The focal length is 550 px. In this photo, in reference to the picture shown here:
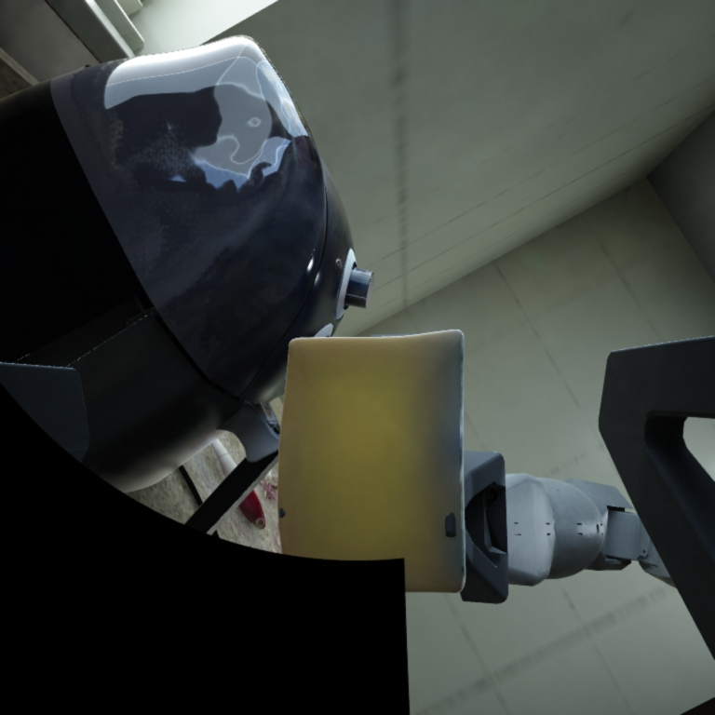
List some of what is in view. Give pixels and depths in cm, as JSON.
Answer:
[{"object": "sponge", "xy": [359, 407], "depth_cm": 20.7}, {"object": "air fryer basket handle", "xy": [256, 428], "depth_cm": 43.5}]

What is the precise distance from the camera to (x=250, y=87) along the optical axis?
35.6cm

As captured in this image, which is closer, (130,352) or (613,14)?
(130,352)

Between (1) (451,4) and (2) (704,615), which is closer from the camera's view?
(2) (704,615)

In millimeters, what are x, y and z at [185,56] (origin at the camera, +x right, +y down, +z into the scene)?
(-114, -199, 366)

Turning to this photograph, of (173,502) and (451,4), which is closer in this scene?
(173,502)

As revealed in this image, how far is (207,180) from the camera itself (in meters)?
0.340

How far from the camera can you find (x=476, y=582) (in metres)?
0.229

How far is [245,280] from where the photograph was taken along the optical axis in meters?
0.344

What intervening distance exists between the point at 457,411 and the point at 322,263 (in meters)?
0.207

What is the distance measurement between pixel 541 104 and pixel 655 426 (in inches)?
49.94

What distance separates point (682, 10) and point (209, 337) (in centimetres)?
123.9

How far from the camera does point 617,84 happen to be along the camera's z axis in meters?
1.286

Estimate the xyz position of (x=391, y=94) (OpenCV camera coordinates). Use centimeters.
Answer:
(5.2, -40.1, 84.5)

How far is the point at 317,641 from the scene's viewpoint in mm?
18

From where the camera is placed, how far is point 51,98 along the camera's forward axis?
35.2 cm

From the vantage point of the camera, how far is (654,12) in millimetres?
1036
